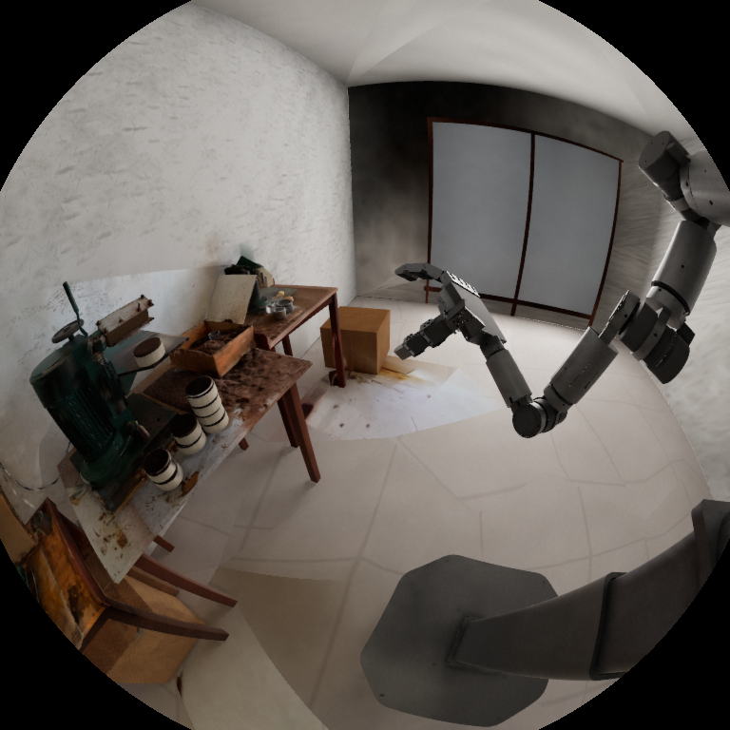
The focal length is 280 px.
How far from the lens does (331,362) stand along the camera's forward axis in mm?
2301

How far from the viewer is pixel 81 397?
475 mm

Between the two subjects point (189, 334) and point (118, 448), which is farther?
point (189, 334)

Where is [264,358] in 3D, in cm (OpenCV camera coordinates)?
(-39.6, -2.4, 105.3)

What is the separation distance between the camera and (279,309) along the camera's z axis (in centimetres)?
134.7

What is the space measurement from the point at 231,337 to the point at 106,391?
0.600 m

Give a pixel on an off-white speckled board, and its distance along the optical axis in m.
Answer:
(236, 304), 1.249 m

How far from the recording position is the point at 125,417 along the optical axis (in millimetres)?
643

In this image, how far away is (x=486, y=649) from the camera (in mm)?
327

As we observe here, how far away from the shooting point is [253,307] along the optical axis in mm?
1392

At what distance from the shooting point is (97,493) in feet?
1.534

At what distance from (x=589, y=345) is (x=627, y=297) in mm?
97

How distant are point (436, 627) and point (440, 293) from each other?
0.907m

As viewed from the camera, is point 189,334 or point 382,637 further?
point 189,334

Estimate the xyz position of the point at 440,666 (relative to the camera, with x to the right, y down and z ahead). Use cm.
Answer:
(21.2, 84.6, 42.6)

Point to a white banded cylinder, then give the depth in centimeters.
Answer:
(158, 466), 54.1 centimeters

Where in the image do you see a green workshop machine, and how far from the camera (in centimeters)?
[115,472], 52.6 centimeters

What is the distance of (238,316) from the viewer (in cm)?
123.7

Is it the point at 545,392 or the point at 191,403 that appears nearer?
the point at 545,392

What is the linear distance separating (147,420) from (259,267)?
1.004 metres
